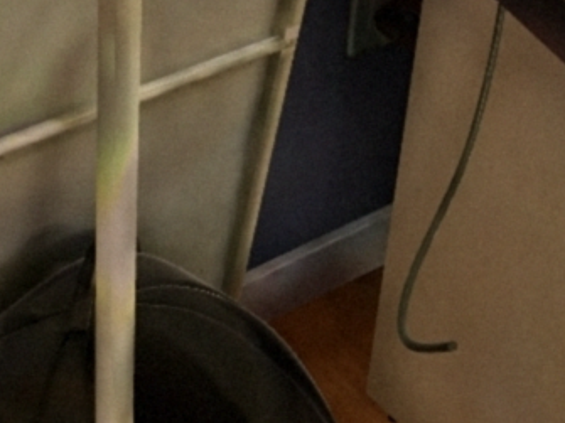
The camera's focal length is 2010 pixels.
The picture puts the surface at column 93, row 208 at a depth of 5.4 ft.
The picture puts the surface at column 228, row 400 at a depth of 5.2 ft.
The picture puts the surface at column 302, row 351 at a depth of 7.2 ft.
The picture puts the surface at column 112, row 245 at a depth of 3.5 ft.
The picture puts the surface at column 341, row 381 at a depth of 7.1 ft.
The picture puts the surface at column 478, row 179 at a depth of 6.0 ft.
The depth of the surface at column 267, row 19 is 5.2 ft.
